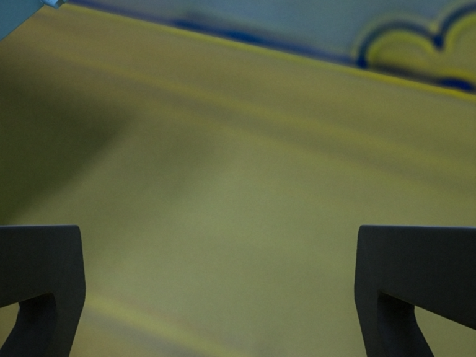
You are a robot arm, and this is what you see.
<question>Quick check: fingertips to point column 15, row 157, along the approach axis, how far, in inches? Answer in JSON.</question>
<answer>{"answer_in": 3.9}</answer>
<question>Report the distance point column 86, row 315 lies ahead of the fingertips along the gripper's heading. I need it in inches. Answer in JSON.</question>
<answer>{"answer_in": 1.8}</answer>
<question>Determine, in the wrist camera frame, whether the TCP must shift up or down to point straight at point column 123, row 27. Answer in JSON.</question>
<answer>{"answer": "up"}</answer>
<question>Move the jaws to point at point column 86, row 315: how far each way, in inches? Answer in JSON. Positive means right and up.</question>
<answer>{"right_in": -1.6, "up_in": -1.5}</answer>
